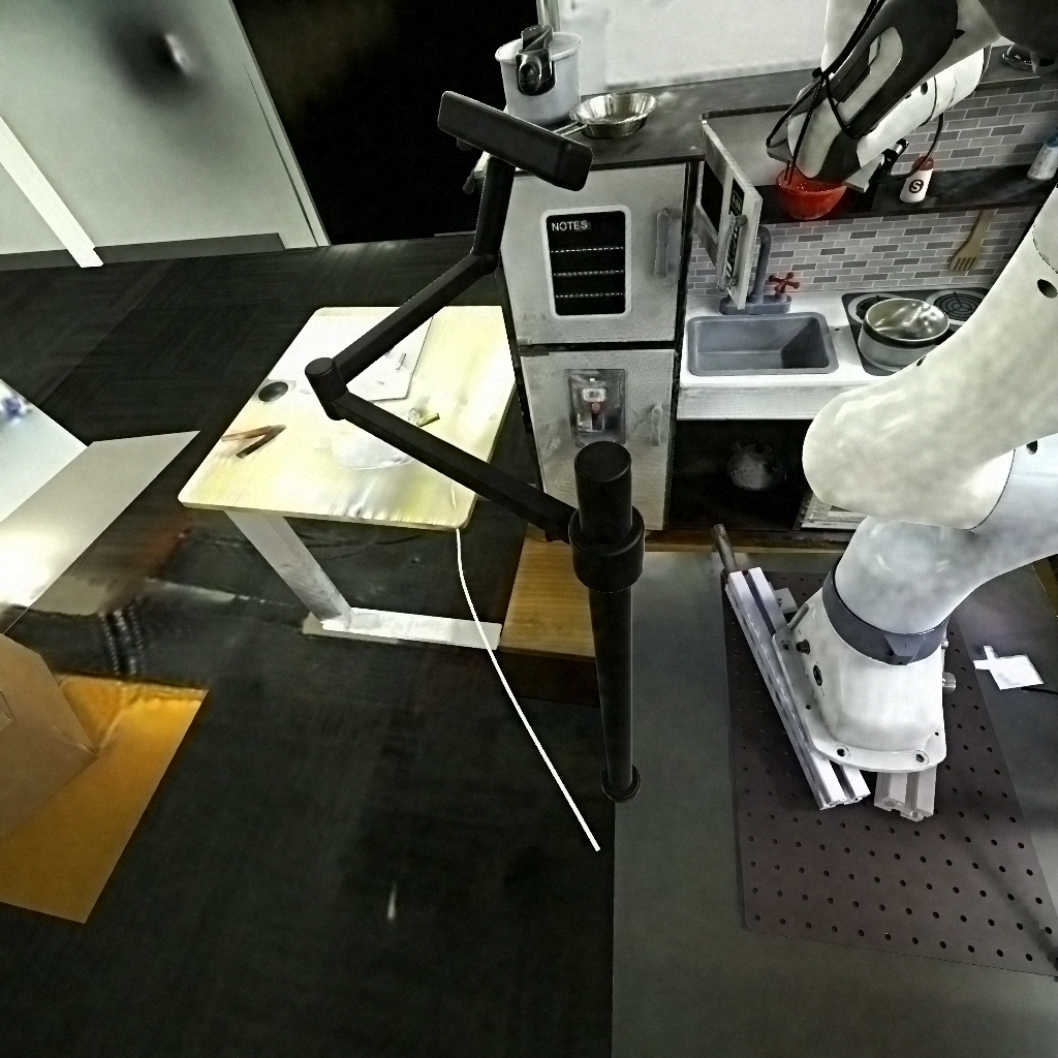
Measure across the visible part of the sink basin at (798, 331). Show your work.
Physical size ≈ 25.5 cm
Edge pixels: (688, 346), (832, 342)
Size in the image = √((832 - 688)² + (346 - 342)²) = 144 px
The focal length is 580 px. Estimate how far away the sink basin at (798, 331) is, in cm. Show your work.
Depth = focal length × physical size / size in the image = 580 × 25.5 / 144 = 102.7 cm
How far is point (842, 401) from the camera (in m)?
0.47
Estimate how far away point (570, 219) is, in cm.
86.1
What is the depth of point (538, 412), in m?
1.17
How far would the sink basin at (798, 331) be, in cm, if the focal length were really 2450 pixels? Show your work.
Depth = focal length × physical size / size in the image = 2450 × 25.5 / 144 = 433.9 cm
